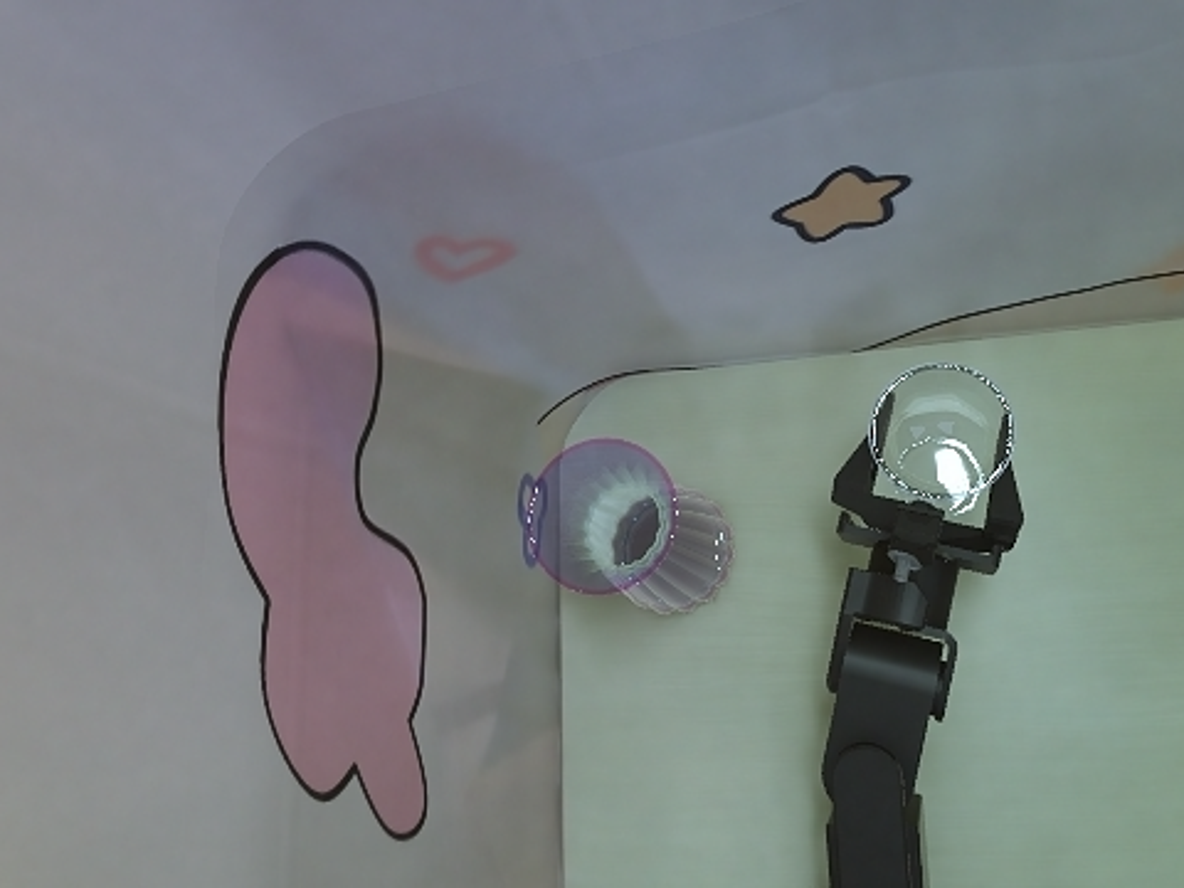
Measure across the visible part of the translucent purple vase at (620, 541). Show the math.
Real size ≈ 9.4 cm
Opposite edges: (582, 594), (670, 476)
Apparent size = √((670 − 582)² + (594 − 476)²) = 147 px
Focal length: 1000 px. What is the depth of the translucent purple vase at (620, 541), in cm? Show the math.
Distance = focal length × real size ÷ apparent size = 1000 × 9.4 ÷ 147 = 63.9 cm
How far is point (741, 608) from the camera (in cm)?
83.7
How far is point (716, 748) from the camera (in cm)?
81.8
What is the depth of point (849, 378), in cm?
85.9
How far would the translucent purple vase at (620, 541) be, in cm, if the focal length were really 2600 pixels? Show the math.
Distance = focal length × real size ÷ apparent size = 2600 × 9.4 ÷ 147 = 166.3 cm
